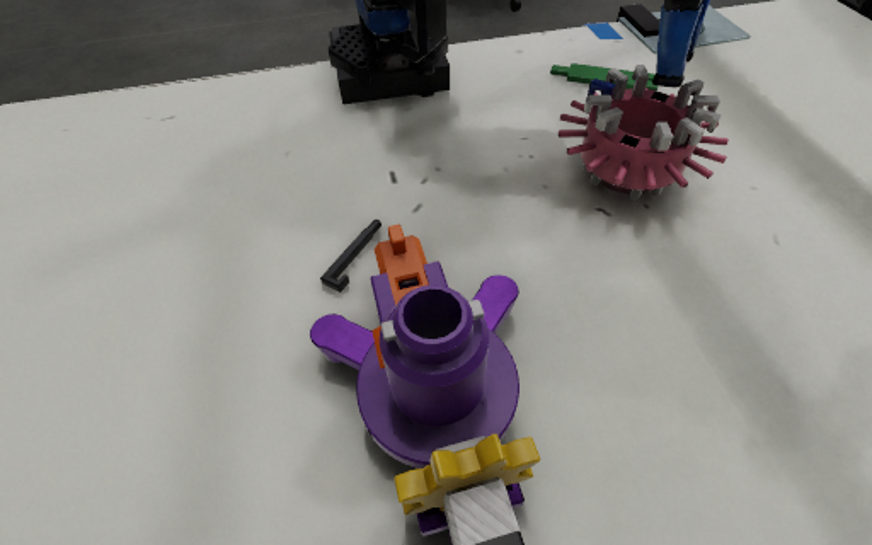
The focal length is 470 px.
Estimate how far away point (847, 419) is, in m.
0.24
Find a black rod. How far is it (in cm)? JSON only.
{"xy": [341, 264], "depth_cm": 30.3}
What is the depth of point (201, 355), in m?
0.27
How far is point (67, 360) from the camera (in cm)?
27.5
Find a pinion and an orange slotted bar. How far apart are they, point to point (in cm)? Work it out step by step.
Pinion: pixel (508, 465), depth ≈ 18.1 cm
Orange slotted bar: pixel (390, 261), depth ≈ 27.8 cm
Gap across the image ≈ 9.8 cm
Depth gap = 27.8 − 18.1 = 9.7 cm
Total distance = √(gap across the image² + depth gap²) = √(9.8² + 9.7²) = 13.8 cm
